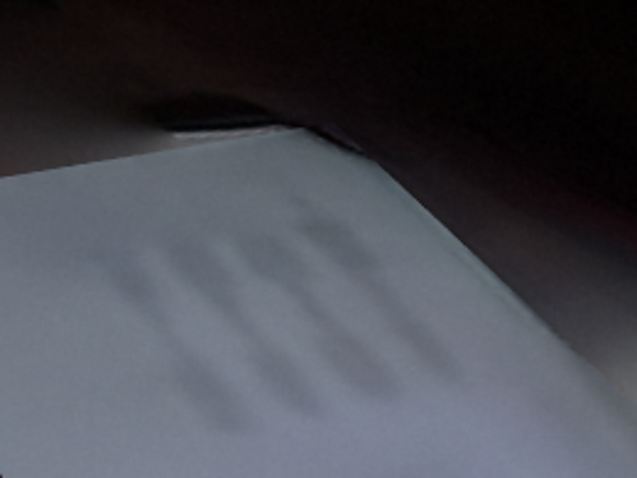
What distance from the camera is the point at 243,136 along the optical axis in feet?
2.486

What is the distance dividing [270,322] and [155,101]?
180 millimetres

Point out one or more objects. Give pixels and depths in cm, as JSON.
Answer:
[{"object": "white paper sheet", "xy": [405, 427], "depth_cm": 58.1}]

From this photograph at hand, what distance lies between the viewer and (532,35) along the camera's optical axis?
34.56 inches

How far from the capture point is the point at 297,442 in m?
0.569

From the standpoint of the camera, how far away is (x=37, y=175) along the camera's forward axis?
0.707 metres

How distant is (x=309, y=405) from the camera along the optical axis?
587 millimetres

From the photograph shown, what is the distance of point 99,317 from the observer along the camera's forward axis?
2.040 ft

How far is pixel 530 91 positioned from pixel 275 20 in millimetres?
127

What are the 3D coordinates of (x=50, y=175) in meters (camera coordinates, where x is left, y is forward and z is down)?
(0.103, 0.708, -0.024)

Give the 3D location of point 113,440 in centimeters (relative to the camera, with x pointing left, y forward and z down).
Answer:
(6.2, 56.1, 6.1)

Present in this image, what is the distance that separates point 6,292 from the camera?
0.630 meters

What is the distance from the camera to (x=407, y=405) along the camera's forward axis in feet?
1.943
